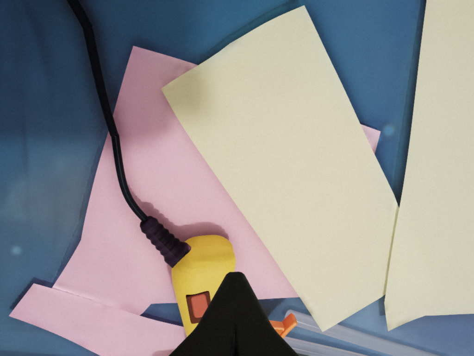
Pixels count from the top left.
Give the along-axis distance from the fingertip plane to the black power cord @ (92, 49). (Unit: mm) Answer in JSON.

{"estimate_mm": 67}

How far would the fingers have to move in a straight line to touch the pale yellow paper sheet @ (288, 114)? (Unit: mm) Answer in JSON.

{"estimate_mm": 79}

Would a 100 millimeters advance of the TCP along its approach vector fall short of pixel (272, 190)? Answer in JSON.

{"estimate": false}

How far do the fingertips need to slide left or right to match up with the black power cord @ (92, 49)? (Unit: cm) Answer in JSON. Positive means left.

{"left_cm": 5.2}

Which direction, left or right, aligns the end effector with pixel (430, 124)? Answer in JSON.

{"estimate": "right"}

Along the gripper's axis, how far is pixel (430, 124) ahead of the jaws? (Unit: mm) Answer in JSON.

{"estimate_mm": 75}

